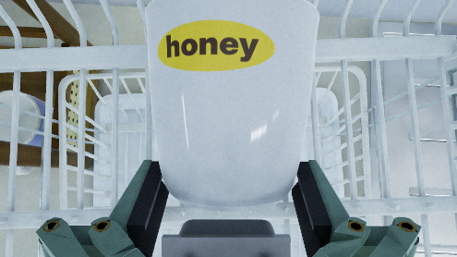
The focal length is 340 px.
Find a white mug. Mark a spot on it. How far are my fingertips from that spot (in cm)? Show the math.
Where the fingertips would meet: at (230, 167), depth ≈ 19.6 cm
White mug: at (223, 133), depth ≈ 13.8 cm
Forward = object depth − fingertip depth = 13.8 − 19.6 = -5.8 cm
Right of the fingertips ≈ -0.2 cm
Down from the fingertips ≈ -2.0 cm
Distance = √(forward² + right² + down²) = √((-5.8)² + (-0.2)² + (-2.0)²) = 6.1 cm
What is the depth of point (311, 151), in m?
0.564
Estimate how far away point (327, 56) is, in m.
0.217
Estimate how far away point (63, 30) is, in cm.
44.9
